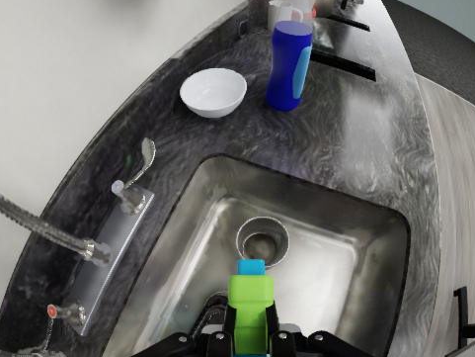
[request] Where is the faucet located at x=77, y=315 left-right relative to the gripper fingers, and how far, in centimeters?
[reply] Maybe 24.7cm left.
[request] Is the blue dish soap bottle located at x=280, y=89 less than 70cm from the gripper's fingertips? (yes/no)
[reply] Yes.
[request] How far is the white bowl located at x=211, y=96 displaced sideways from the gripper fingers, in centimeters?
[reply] 8.2cm left, roughly.
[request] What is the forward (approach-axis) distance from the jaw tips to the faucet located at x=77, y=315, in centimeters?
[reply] The faucet located at x=77, y=315: 6.9cm.
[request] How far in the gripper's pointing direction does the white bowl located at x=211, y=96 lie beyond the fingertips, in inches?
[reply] Looks like 12.5in.
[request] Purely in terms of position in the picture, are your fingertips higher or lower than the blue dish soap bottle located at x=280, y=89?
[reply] The fingertips are lower in the picture.
